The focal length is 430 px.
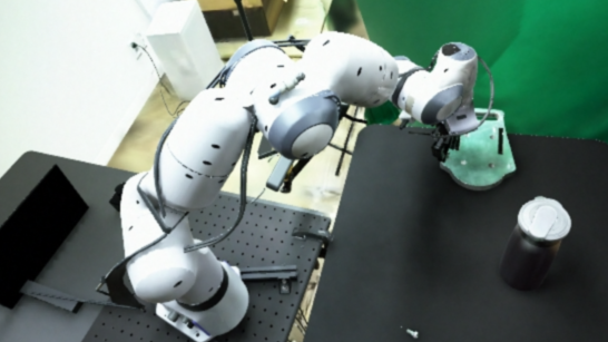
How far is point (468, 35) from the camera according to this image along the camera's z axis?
4.000 ft

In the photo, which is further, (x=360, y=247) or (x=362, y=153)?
(x=362, y=153)

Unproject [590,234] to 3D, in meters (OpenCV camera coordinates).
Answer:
(0.667, 0.147, 1.001)

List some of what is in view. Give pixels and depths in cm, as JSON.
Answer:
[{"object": "white lid", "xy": [543, 218], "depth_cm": 79.3}, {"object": "thermos flask", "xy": [532, 265], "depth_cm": 85.8}, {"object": "black rectangular panel", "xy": [2, 256], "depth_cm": 110.7}]

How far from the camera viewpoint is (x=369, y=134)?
1.32m

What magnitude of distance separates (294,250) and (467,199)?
18.29 inches

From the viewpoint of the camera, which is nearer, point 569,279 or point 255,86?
point 255,86

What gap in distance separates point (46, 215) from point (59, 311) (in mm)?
259

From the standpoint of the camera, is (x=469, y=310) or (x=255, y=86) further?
(x=469, y=310)

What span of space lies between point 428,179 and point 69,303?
1002 millimetres

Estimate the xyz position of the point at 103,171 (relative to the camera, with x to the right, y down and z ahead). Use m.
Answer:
(-0.675, -0.001, 1.473)

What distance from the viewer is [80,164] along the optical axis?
4.972 feet

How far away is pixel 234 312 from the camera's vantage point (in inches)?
38.28

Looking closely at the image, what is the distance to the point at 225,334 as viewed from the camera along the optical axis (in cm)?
102.5

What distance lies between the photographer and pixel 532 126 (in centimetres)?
124.8

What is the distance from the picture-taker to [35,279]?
4.096 ft

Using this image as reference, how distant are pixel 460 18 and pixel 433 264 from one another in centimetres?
68.5

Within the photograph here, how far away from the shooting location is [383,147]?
50.17 inches
